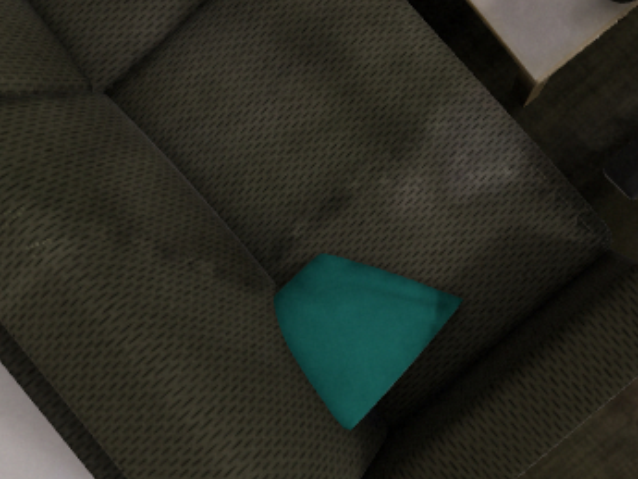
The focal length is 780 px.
[request] Is it the case that point <524, 402> is closer to the camera than point <367, 198>? Return a boolean.
[reply] true
[request] How far from the camera would you say the teal cushion near <333, 344> is?
[reply] 1.22m
[request] Less than 0.6m from the camera: is that where point <372, 296> is? Return a boolean.
[reply] false
[request] Range to point <605, 6>?
[reply] 1.20m
[request] Depth-wise, which is further back, point <280, 239> or point <130, 344>?
[reply] point <280, 239>
[request] From the camera, how far is point <184, 276>?
[reply] 1.17m
[request] Quick check: how far is the teal cushion near <333, 344> from point <280, 239>?
[reply] 0.21m
